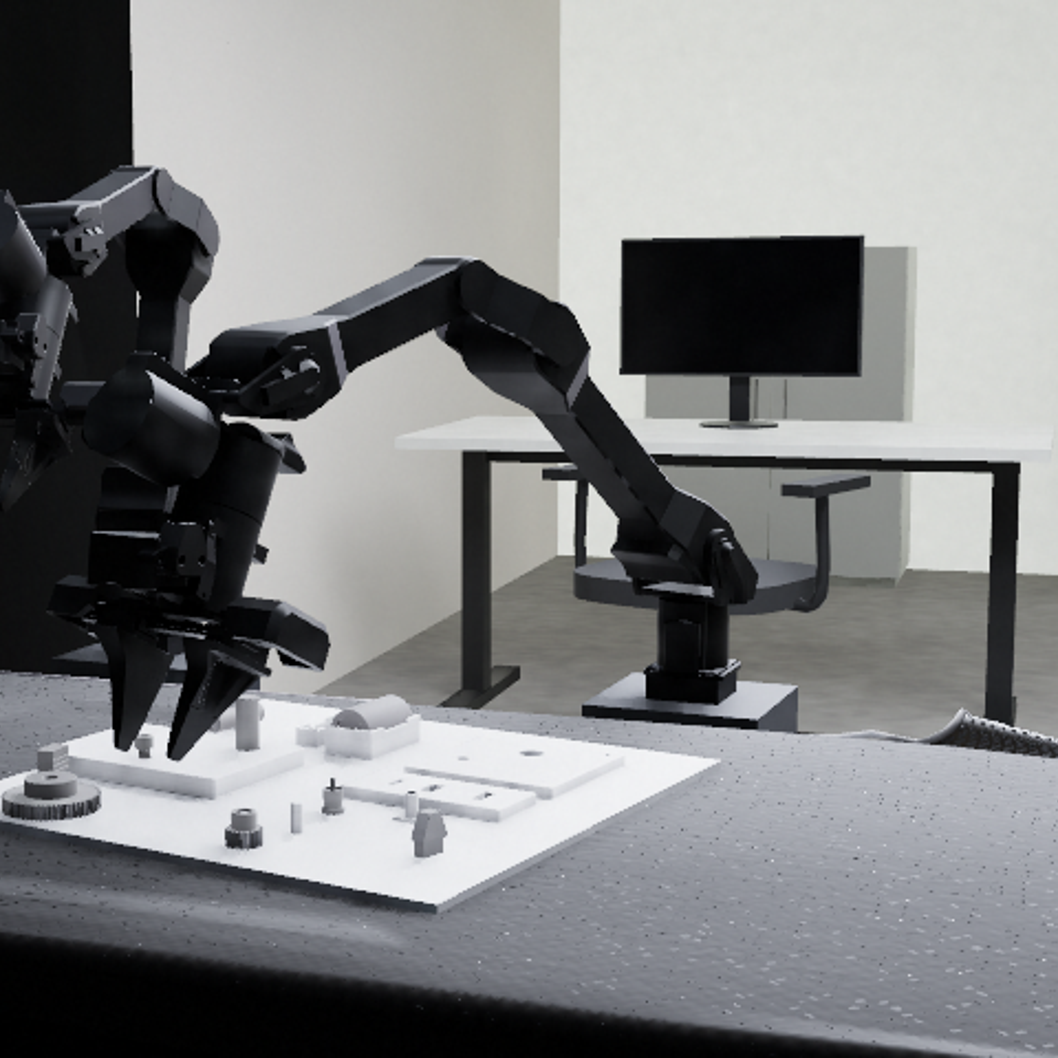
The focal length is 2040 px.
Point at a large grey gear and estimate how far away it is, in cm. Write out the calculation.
Position in the image: (36, 796)
Edge pixels: (0, 796), (100, 796)
Apparent size = 100 - 0 = 100 px
Actual size: about 6.4 cm
Distance from the camera = focal length * actual size / apparent size = 2040 * 6.4 / 100 = 130.6 cm
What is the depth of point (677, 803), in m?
1.309
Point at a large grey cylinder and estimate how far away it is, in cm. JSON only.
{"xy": [400, 710], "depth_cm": 145.0}
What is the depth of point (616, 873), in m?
1.159
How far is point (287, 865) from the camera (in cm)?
116.5
